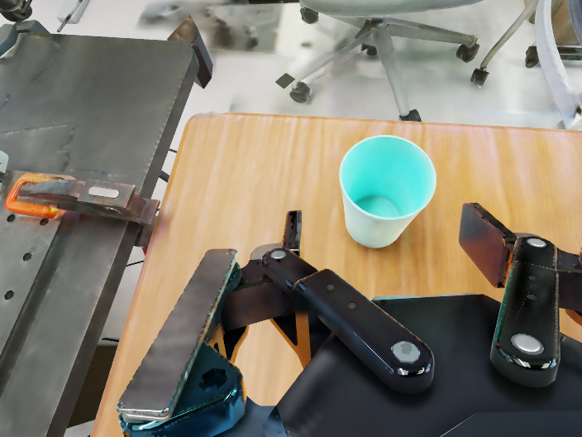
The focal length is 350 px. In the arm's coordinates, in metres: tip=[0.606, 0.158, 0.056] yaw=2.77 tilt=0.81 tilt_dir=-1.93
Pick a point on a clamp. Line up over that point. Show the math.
Clamp: pixel (103, 193)
Going straight down, the gripper lands at: (376, 222)
Error right in the picture ≈ -0.160 m
Error up in the picture ≈ 0.036 m
Picture right, in the arm's axes = (cos(yaw), sin(yaw)) = (cos(2.77), sin(2.77)) = (-0.932, 0.363)
Picture up, in the arm's axes = (-sin(yaw), cos(yaw)) = (-0.363, -0.932)
Move = error right × picture right + error up × picture up = -0.160 × (-0.932, 0.363) + 0.036 × (-0.363, -0.932) = (0.136, -0.092) m
Goal = tip + move = (0.606, 0.158) + (0.136, -0.092) = (0.742, 0.066) m
Distance to move = √(0.136² + (-0.092)²) = 0.164 m
Lined up already (within 0.02 m)? 0.164 ≥ 0.02, so no
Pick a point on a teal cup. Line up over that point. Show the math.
Teal cup: pixel (375, 213)
Going straight down, the gripper lands at: (376, 222)
Error right in the picture ≈ 0.009 m
Error up in the picture ≈ 0.026 m
Picture right, in the arm's axes = (cos(yaw), sin(yaw)) = (cos(2.77), sin(2.77)) = (-0.932, 0.363)
Picture up, in the arm's axes = (-sin(yaw), cos(yaw)) = (-0.363, -0.932)
Move = error right × picture right + error up × picture up = 0.009 × (-0.932, 0.363) + 0.026 × (-0.363, -0.932) = (-0.018, -0.021) m
Goal = tip + move = (0.606, 0.158) + (-0.018, -0.021) = (0.588, 0.137) m
Distance to move = √((-0.018)² + (-0.021)²) = 0.028 m
Lined up already (within 0.02 m)? 0.028 ≥ 0.02, so no
